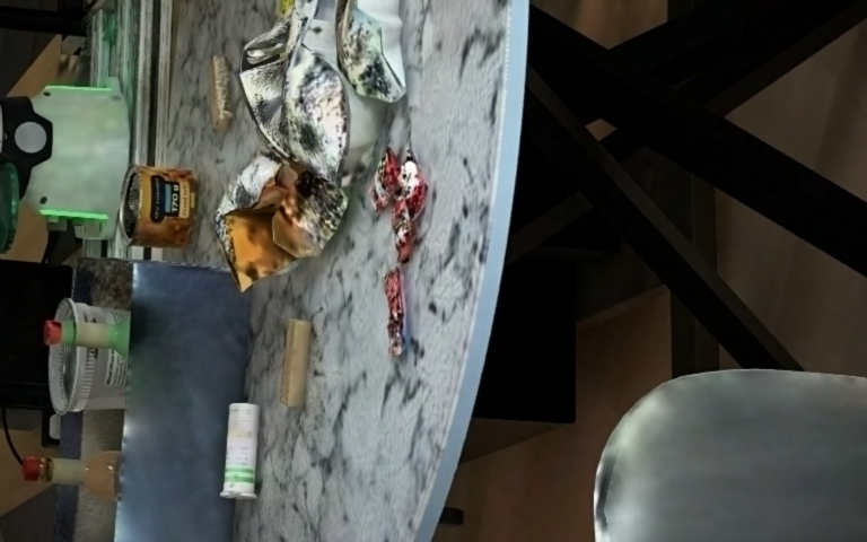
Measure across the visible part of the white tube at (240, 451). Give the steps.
Real size: about 7.4 cm
Edges: (239, 481), (244, 403)
Size in the image = sqrt((244 - 239)^2 + (481 - 403)^2) = 78 px
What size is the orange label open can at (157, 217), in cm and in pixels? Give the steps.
Real size: about 8.3 cm
Edges: (156, 248), (161, 168)
Size in the image = sqrt((161 - 156)^2 + (248 - 168)^2) = 80 px
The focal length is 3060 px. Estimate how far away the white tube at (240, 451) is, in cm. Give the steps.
Depth = focal length * real size / size in the image = 3060 * 7.4 / 78 = 290.3 cm
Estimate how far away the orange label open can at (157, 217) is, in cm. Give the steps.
Depth = focal length * real size / size in the image = 3060 * 8.3 / 80 = 317.5 cm
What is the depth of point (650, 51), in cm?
290.3
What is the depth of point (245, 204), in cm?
270.6
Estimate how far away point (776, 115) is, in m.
3.596
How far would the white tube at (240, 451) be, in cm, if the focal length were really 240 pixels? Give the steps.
Depth = focal length * real size / size in the image = 240 * 7.4 / 78 = 22.8 cm
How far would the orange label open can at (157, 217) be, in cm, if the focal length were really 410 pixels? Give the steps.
Depth = focal length * real size / size in the image = 410 * 8.3 / 80 = 42.5 cm
